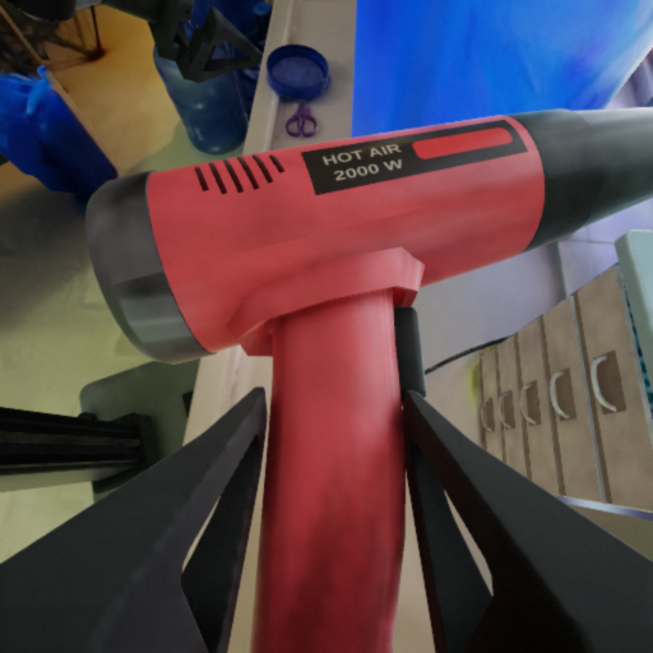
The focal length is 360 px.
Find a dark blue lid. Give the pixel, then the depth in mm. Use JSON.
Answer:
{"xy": [296, 78], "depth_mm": 696}

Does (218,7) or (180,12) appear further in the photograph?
(218,7)

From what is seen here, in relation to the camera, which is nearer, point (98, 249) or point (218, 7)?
point (98, 249)

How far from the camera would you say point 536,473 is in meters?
0.337

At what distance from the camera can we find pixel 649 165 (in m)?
0.139

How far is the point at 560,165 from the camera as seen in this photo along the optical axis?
127mm

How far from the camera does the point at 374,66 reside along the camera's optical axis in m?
0.388

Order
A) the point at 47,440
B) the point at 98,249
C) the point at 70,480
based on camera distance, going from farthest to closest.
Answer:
the point at 70,480 > the point at 47,440 > the point at 98,249

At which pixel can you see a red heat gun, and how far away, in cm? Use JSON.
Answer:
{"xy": [283, 235], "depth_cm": 11.2}

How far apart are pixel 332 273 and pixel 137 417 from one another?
3.067 feet

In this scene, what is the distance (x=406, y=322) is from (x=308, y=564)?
0.253ft

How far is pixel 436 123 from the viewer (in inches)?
14.99

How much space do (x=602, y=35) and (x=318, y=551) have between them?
0.508 metres

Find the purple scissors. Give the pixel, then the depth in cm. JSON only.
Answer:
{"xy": [301, 126], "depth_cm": 65.7}

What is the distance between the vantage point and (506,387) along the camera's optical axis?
41.0cm

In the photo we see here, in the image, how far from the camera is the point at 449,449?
0.075 metres

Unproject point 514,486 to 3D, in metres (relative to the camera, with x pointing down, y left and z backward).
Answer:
(0.028, -0.033, -0.063)

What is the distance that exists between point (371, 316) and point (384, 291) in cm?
1.3

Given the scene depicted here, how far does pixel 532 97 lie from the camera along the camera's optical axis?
393mm

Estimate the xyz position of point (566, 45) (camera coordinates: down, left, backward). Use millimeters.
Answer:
(-273, -233, -346)
